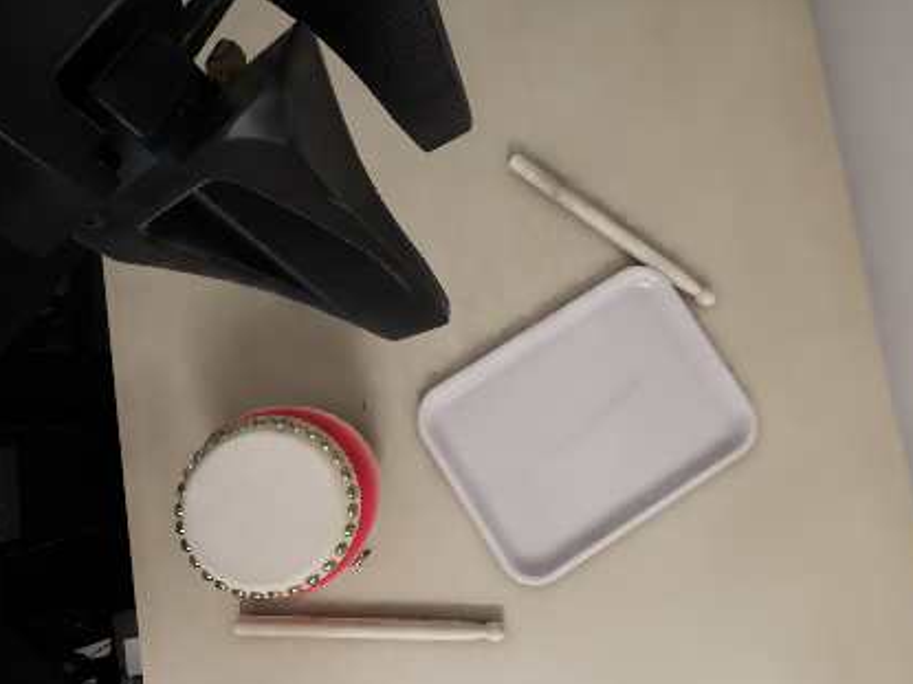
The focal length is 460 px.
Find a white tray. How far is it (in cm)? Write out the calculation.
Pixel: (621, 361)
Edges: (463, 503), (710, 340)
Span in pixels = √((710 - 463)² + (503 - 340)²) = 296 px
Physical span ≈ 26.4 cm
Distance from the camera = focal length × physical span / span in pixels = 460 × 26.4 / 296 = 41.0 cm
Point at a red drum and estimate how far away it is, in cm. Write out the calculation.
Pixel: (240, 498)
Edges: (176, 503), (380, 503)
Span in pixels = 380 - 176 = 204 px
Physical span ≈ 13.3 cm
Distance from the camera = focal length × physical span / span in pixels = 460 × 13.3 / 204 = 30.0 cm
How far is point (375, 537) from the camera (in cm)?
40.9
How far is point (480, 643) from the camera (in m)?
0.406
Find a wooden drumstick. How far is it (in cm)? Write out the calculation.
Pixel: (287, 627)
Edges: (235, 624), (505, 631)
Span in pixels = √((505 - 235)² + (631 - 624)²) = 270 px
Physical span ≈ 22.6 cm
Distance from the camera = focal length × physical span / span in pixels = 460 × 22.6 / 270 = 38.5 cm
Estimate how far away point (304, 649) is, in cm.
40.1
